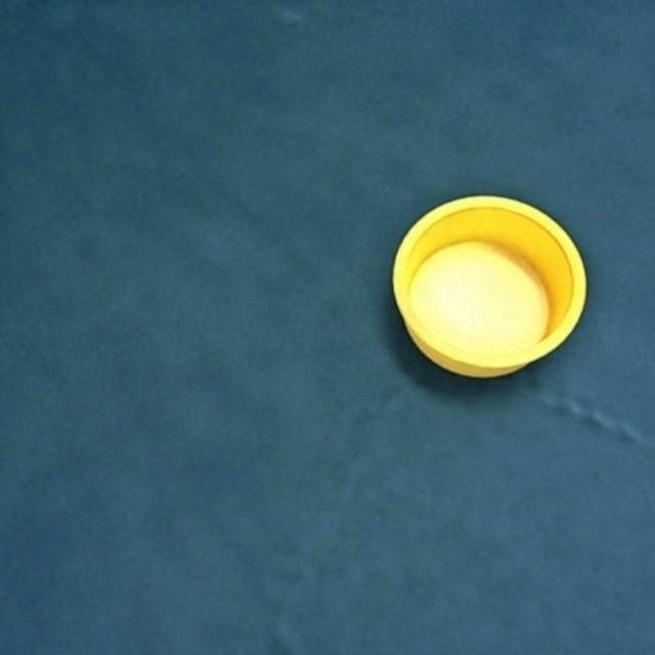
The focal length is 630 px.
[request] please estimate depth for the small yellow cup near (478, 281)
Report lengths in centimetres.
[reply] 17.7cm
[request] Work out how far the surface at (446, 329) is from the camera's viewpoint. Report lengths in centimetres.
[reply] 17.2cm
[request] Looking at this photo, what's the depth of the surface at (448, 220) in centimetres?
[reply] 16.9cm
